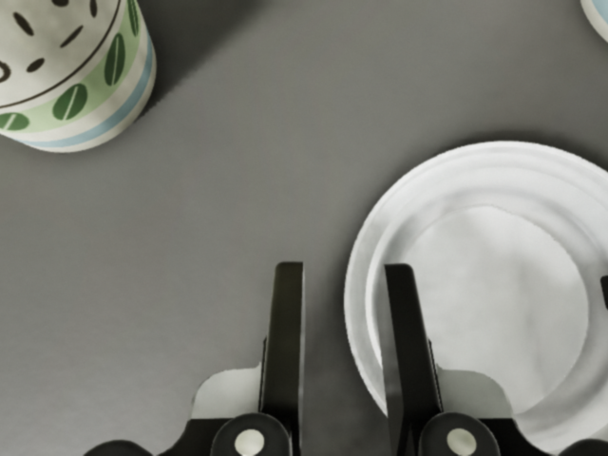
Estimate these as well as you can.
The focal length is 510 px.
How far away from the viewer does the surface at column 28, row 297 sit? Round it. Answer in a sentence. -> Along the camera's viewing axis, the surface at column 28, row 297 is 16 centimetres out.
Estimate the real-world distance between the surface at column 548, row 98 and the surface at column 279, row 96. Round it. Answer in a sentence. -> From the surface at column 548, row 98 to the surface at column 279, row 96 it is 9 centimetres.
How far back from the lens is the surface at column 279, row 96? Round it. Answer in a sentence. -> The surface at column 279, row 96 sits 17 centimetres from the camera.
